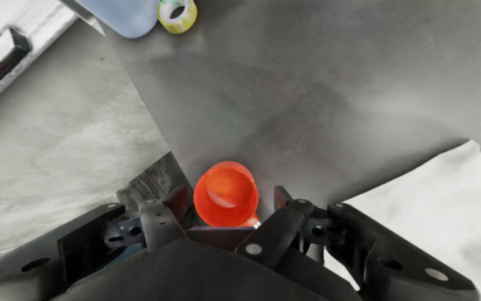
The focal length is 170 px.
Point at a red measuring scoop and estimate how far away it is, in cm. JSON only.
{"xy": [214, 193], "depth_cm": 17.4}
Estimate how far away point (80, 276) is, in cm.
7.3
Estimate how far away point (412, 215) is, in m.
0.136
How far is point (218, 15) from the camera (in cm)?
20.7
